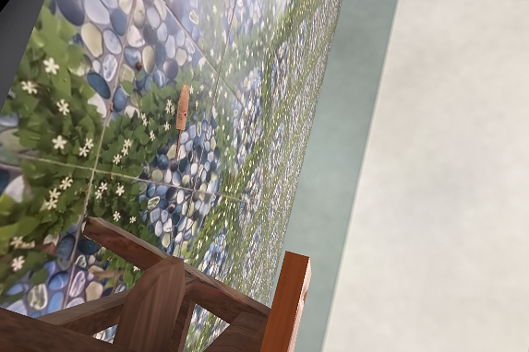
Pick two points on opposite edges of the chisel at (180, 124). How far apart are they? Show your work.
Physical size ~ 19.6 cm
Edges: (176, 159), (185, 84)
Size in pixels = sqrt((185 - 176)**2 + (159 - 84)**2) = 76 px
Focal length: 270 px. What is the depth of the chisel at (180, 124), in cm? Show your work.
Depth = focal length * physical size / size in pixels = 270 * 19.6 / 76 = 69.6 cm
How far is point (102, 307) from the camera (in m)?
0.247
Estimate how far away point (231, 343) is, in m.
0.268
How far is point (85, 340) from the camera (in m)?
0.193
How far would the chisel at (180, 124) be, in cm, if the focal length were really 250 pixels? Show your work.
Depth = focal length * physical size / size in pixels = 250 * 19.6 / 76 = 64.5 cm
